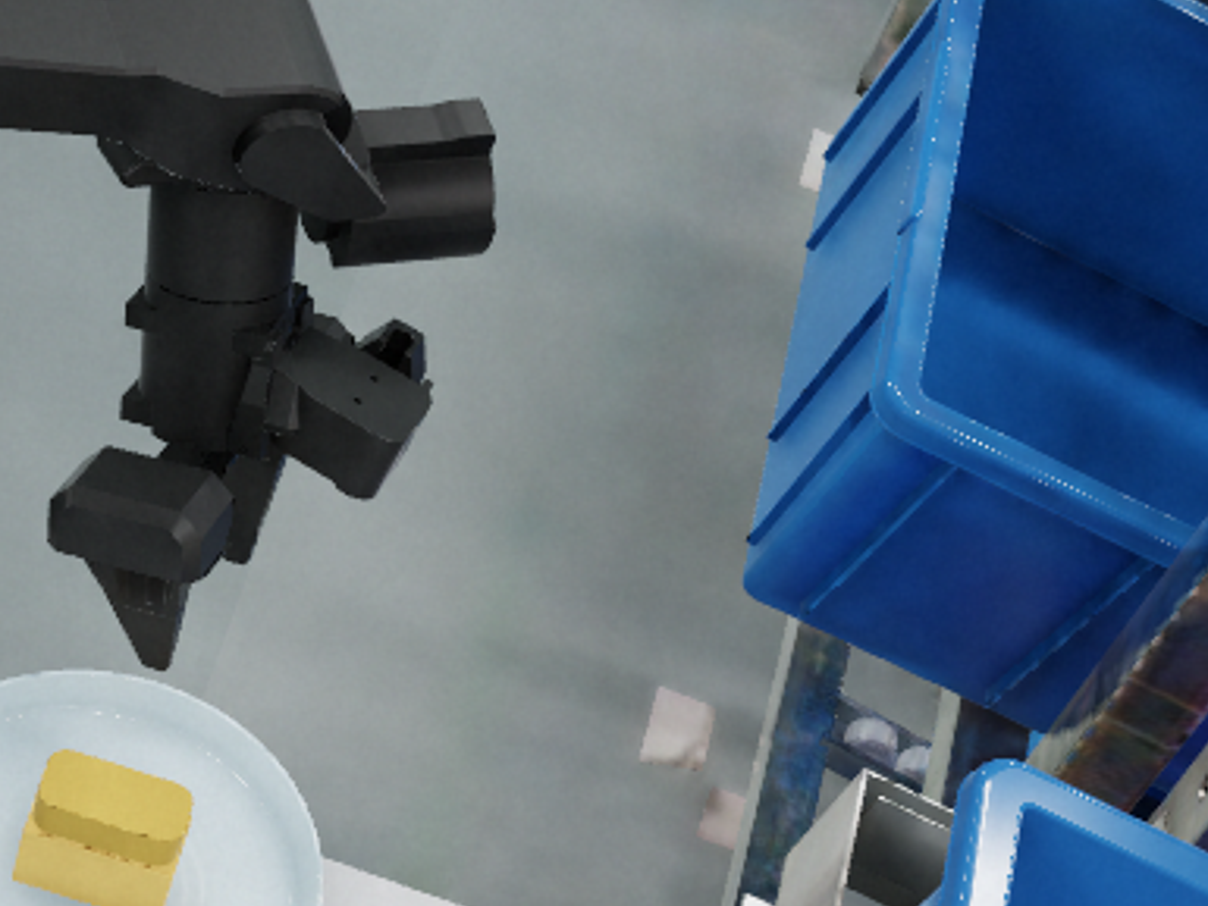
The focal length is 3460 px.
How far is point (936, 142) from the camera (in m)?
1.581
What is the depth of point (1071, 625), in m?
1.582
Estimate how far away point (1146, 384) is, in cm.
182.1
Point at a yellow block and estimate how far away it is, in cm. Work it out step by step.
Location: (114, 860)
Endpoints: (31, 811), (178, 857)
Span in pixels = sqrt((178 - 31)^2 + (857 - 811)^2) = 154 px
True span ≈ 6.0 cm
Depth = focal length * true span / span in pixels = 3460 * 6.0 / 154 = 134.8 cm
